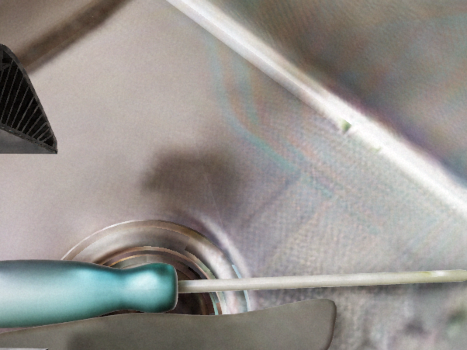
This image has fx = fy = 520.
Along the tool axis, the point at [49, 72] sits beyond the tool tip by 4.7 in.
Along the tool axis, the point at [439, 317] sits beyond the tool tip by 3.8 in.
Along the tool axis, the point at [413, 252] sits beyond the tool tip by 4.3 in.
To grasp the point at [439, 317], the jaws have to slide right.
The off-center distance of the point at [413, 252] from the gripper centerline is 6.4 in right.
Aiming the end effector at the point at [49, 72] requires, in the camera image, a move up.
